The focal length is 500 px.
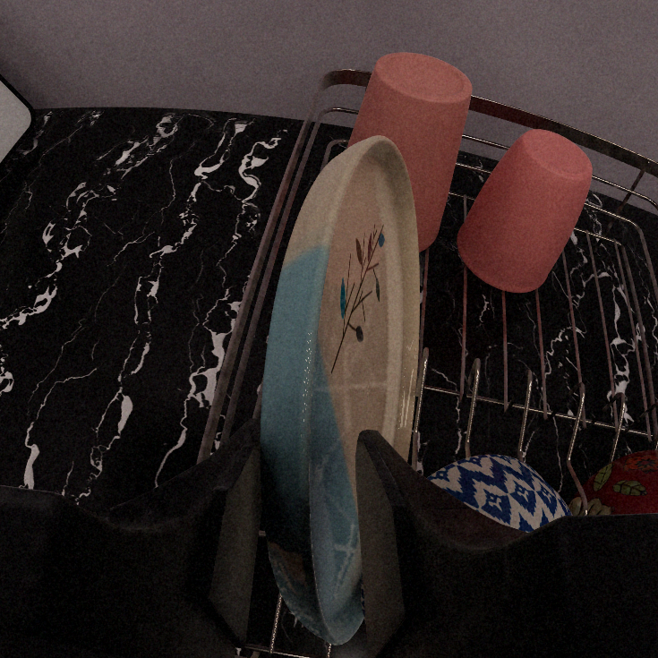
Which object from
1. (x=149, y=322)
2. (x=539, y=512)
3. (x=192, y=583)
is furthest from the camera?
(x=149, y=322)

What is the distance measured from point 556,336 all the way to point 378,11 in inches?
12.83

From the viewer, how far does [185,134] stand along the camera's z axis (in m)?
0.470

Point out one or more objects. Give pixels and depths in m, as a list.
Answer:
- metal wire dish rack (576, 133): 0.354 m

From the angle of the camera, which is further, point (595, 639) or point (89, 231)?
point (89, 231)

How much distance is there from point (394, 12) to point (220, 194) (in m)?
0.230

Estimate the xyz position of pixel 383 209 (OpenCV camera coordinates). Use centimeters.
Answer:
(2.5, -5.5, 22.5)

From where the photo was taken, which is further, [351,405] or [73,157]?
[73,157]

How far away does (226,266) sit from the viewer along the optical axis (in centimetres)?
38.3

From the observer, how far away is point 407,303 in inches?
11.78

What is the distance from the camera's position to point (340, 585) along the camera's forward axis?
18.9 cm

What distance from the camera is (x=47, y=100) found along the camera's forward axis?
0.495 meters

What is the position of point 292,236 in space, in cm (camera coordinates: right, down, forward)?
(-1.0, -2.5, 13.4)

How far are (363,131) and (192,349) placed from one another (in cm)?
18.5

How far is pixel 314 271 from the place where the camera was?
120 mm

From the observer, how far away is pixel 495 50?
0.410m

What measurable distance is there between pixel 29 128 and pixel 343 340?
46.9 centimetres

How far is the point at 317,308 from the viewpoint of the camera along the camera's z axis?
11.6 centimetres
